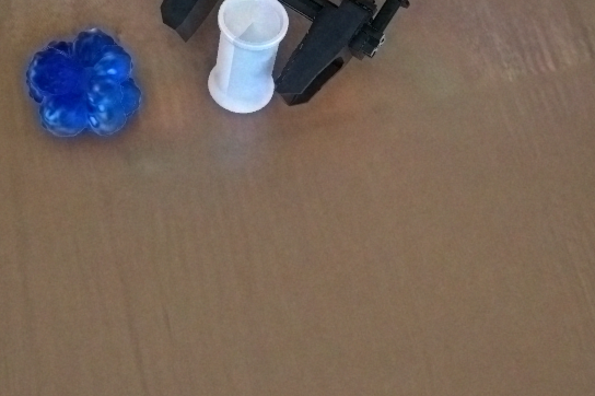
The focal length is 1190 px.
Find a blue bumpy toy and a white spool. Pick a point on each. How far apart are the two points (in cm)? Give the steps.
Blue bumpy toy: pixel (101, 97), depth ≈ 49.1 cm
White spool: pixel (246, 15), depth ≈ 49.3 cm
Offset across the image ≈ 6.9 cm
Depth offset = 49.3 − 49.1 = 0.2 cm
Distance = √(offset across the image² + depth offset²) = √(6.9² + 0.2²) = 6.9 cm
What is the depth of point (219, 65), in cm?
51.0
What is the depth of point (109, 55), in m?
0.493
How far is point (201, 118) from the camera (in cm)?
52.0
